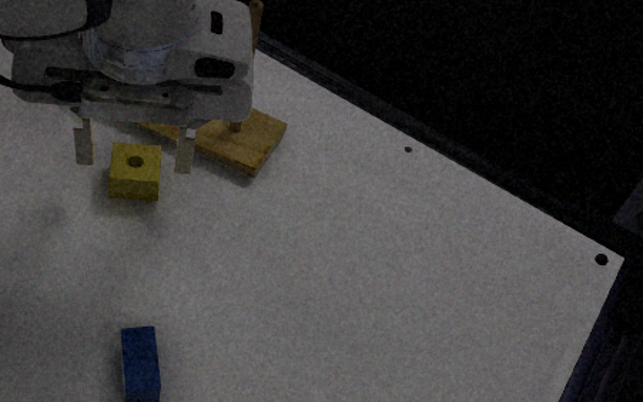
**Question:** Depth-wise, the yellow block @ <141, 183> or the blue block @ <144, 365>: which comes first?
(A) the blue block
(B) the yellow block
**Answer:** A

**Question:** Check which of the point at <599, 327> and the point at <636, 224> is farther from the camera.
(A) the point at <599, 327>
(B) the point at <636, 224>
**Answer:** B

**Question:** Is the point at <67, 79> nearer to the camera than the point at <62, 214>, or the other way round?
(A) the point at <67, 79>
(B) the point at <62, 214>
**Answer:** A

**Question:** Compute the depth of the point at <354, 377> in camera coordinates.
(A) 1.467 meters
(B) 3.037 meters
(C) 0.708 meters
**Answer:** C

